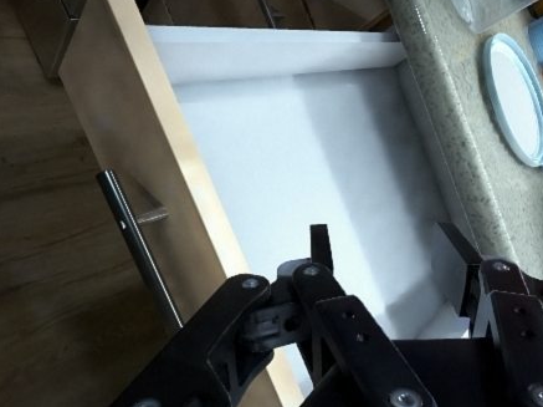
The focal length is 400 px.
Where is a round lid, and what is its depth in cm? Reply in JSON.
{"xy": [502, 81], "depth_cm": 54.4}
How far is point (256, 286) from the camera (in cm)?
11.5
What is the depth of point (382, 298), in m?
0.485
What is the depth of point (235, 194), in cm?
37.5
